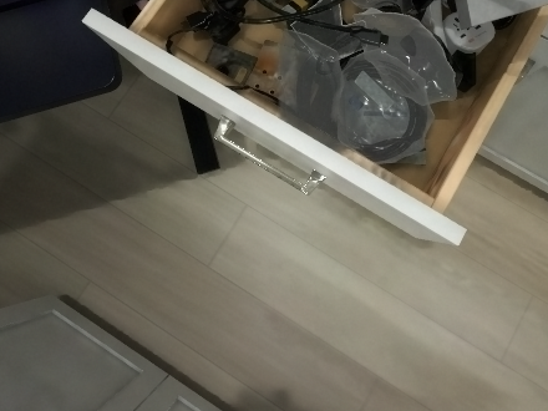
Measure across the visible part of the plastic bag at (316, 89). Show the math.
True size ≈ 7.3 cm
Edge pixels: (279, 98), (343, 83)
Size in the image = √((343 - 279)² + (98 - 83)²) = 66 px
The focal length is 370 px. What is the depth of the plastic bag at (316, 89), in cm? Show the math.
Distance from the camera = focal length × true size / size in the image = 370 × 7.3 / 66 = 40.9 cm
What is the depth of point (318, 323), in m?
1.174
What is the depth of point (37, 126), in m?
1.282
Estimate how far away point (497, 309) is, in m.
1.180
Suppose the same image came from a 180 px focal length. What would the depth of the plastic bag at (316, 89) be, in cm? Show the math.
Distance from the camera = focal length × true size / size in the image = 180 × 7.3 / 66 = 19.9 cm
